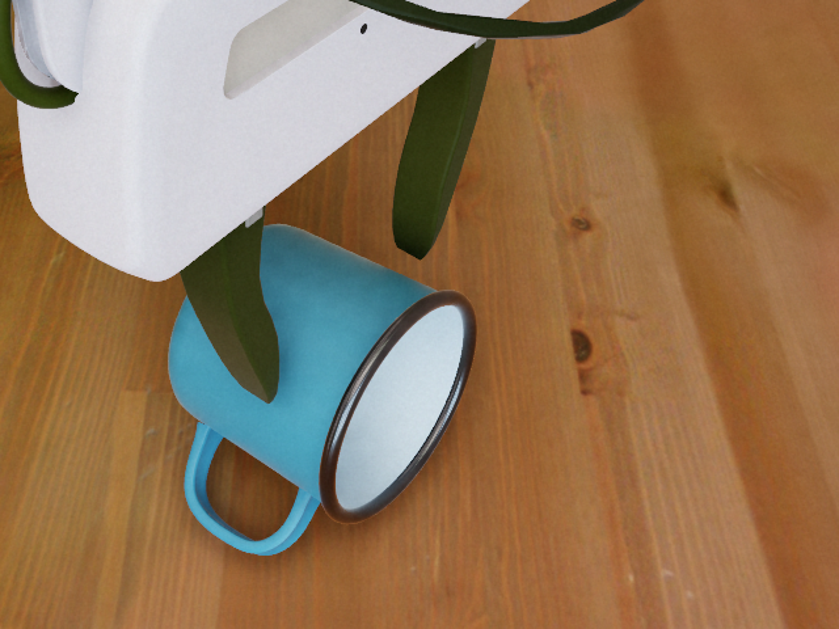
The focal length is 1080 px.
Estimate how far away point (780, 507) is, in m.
0.417
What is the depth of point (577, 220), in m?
0.522
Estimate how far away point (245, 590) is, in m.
0.375
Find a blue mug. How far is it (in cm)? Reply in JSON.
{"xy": [380, 388], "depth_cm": 42.4}
